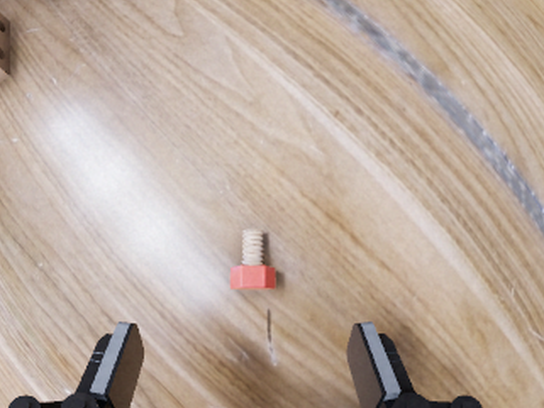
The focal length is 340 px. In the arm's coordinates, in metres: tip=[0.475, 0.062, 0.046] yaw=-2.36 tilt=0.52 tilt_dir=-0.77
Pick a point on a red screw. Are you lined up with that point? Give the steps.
Red screw: at (256, 276)
Going straight down, the gripper lands at: (246, 301)
Offset right in the image ≈ 0.005 m
Offset up in the image ≈ 0.018 m
Image right, in the arm's axes = (cos(yaw), sin(yaw)) = (cos(-2.36), sin(-2.36)) = (-0.710, -0.704)
Image up, in the arm's axes = (-sin(yaw), cos(yaw)) = (0.704, -0.710)
Move = offset right × image right + offset up × image up = 0.005 × (-0.710, -0.704) + 0.018 × (0.704, -0.710) = (0.009, -0.016) m
New position = tip + move = (0.475, 0.062) + (0.009, -0.016) = (0.484, 0.046) m
Distance to move = √(0.009² + (-0.016)²) = 0.018 m
Lined up (within 0.02 m)? 0.018 < 0.02, so yes
